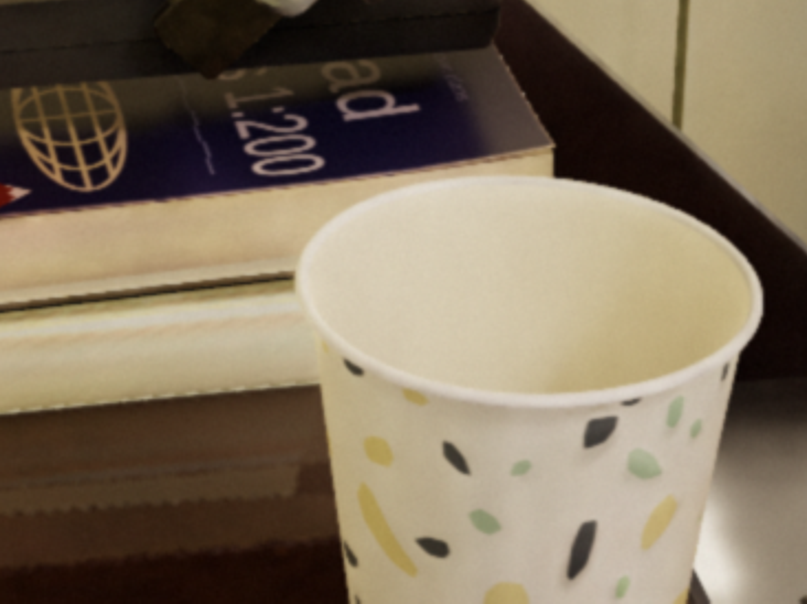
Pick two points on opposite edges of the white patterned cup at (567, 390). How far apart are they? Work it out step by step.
True size ≈ 7.7 cm
Opposite edges: (322, 390), (732, 390)
Apparent size = 732 - 322 = 410 px
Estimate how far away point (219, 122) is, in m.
0.80
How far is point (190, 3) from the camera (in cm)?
75.8
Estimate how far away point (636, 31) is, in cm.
168.9
